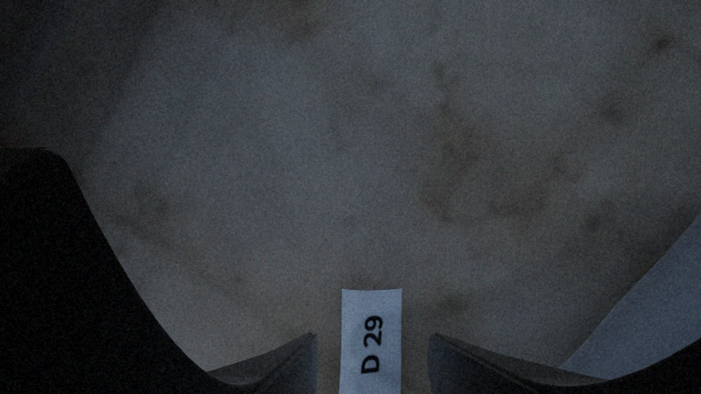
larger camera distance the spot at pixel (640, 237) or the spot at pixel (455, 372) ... The spot at pixel (640, 237)
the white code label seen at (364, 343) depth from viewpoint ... 143 mm
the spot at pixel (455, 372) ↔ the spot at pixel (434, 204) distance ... 55 mm
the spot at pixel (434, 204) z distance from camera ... 141 mm
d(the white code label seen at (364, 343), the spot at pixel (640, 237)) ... 90 mm
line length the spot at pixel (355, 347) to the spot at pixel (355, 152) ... 60 mm
